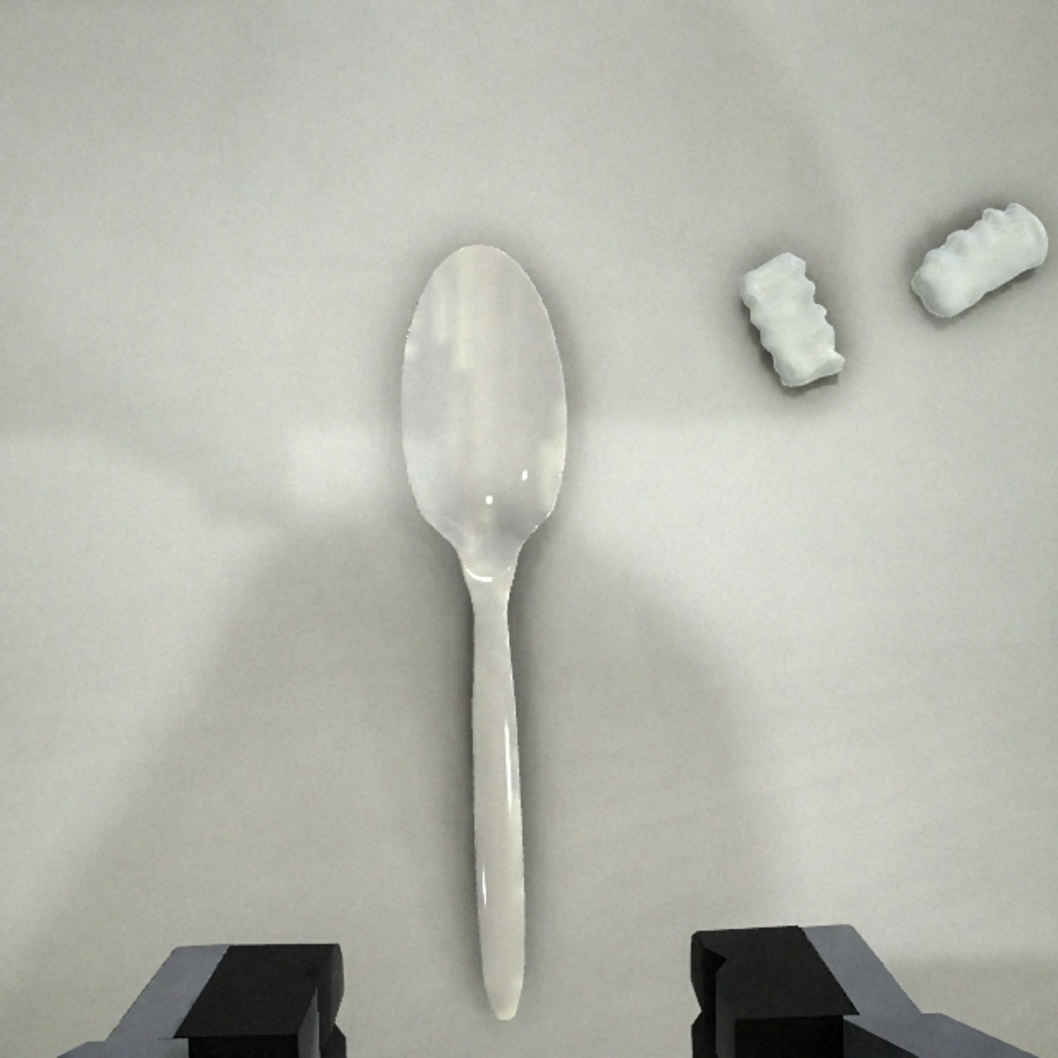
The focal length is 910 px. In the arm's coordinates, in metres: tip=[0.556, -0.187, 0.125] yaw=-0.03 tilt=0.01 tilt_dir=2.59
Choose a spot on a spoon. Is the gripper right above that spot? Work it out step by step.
Spoon: pixel (509, 379)
Going straight down, the gripper lands at: (518, 744)
Offset right in the picture: about 0.000 m
Offset up in the picture: about 0.071 m
Picture right, in the arm's axes = (cos(yaw), sin(yaw)) = (cos(-0.03), sin(-0.03)) = (1.000, -0.030)
Picture up, in the arm's axes = (-sin(yaw), cos(yaw)) = (0.030, 1.000)
Move = offset right * picture right + offset up * picture up = 0.000 * (1.000, -0.030) + 0.071 * (0.030, 1.000) = (0.002, 0.071) m
New position = tip + move = (0.556, -0.187) + (0.002, 0.071) = (0.558, -0.116) m
Length of the move = sqrt(0.002^2 + 0.071^2) = 0.071 m
Lined up (within 0.02 m)? 0.071 >= 0.02, so no
